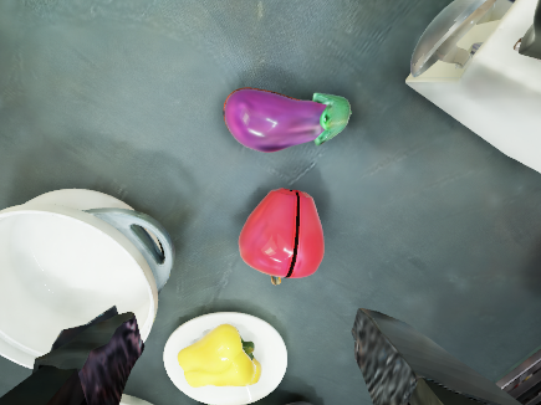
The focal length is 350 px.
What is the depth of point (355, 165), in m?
0.234
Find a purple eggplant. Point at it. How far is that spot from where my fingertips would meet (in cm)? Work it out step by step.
Where the fingertips would meet: at (247, 320), depth ≈ 10.5 cm
Purple eggplant: at (277, 118), depth ≈ 18.9 cm
Forward = object depth − fingertip depth = 18.9 − 10.5 = 8.4 cm
Right of the fingertips ≈ 1.5 cm
Down from the fingertips ≈ -8.0 cm
Distance = √(forward² + right² + down²) = √(8.4² + 1.5² + (-8.0)²) = 11.7 cm
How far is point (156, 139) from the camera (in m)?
0.226
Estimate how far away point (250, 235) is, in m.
0.210
